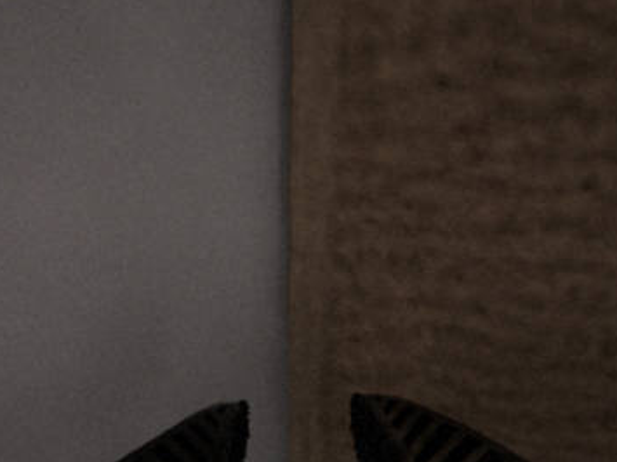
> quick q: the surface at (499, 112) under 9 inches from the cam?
Yes
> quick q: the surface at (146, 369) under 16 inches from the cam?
Yes
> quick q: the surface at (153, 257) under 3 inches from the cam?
No
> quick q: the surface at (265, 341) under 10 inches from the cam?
Yes
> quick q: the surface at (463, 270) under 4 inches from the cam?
No
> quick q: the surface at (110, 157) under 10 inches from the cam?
Yes
